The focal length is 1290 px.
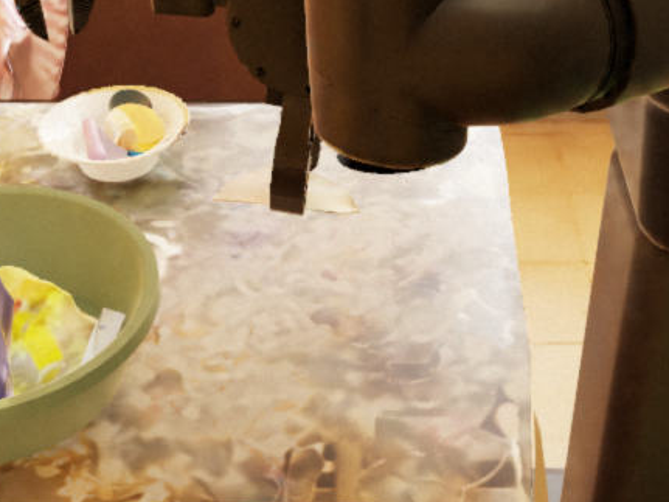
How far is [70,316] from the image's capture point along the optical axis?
105.8 centimetres

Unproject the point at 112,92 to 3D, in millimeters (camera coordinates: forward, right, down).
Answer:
(1375, -237, -169)

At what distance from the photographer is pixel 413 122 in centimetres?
59.2

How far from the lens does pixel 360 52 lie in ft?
1.903

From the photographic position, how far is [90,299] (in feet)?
3.739

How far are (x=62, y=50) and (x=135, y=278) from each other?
60.1cm

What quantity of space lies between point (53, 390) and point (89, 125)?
0.464m

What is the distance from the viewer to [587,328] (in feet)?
4.230

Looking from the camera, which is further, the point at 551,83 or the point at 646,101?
the point at 646,101

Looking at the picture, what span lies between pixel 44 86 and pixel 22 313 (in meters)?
0.600

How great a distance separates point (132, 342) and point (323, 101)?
1.414 feet

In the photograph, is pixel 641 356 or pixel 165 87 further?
pixel 165 87

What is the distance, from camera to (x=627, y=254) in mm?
1103

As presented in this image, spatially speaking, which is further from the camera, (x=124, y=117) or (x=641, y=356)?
(x=124, y=117)

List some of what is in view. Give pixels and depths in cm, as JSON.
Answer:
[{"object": "green basin", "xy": [2, 230], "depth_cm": 114.7}, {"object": "yellow round cap", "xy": [146, 126], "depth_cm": 131.6}, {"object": "cream flat scrap", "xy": [339, 199], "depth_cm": 106.7}, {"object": "white bowl", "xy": [64, 129], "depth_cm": 133.0}]

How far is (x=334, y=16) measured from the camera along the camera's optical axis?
0.580 meters

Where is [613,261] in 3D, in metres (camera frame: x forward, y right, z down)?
(1.161, 0.251, 0.010)

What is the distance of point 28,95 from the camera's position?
5.293 feet
